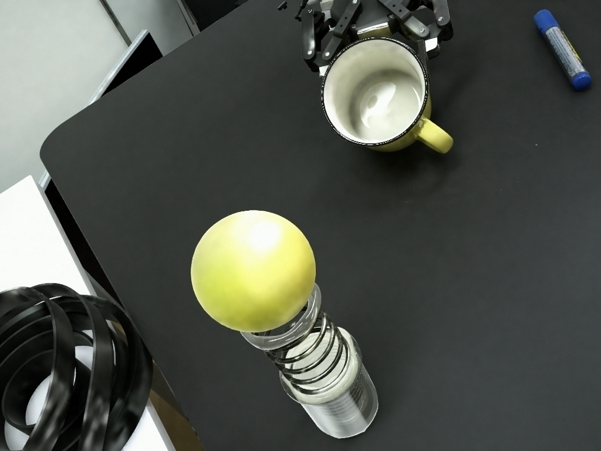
depth reading for the spot at pixel x=524, y=392 = 15.8 inches
depth reading for the yellow enamel mug seen at x=385, y=80 = 23.3 inches
depth reading for the spot at pixel x=159, y=315 = 21.8 inches
depth reading for the spot at pixel x=249, y=299 = 12.3 inches
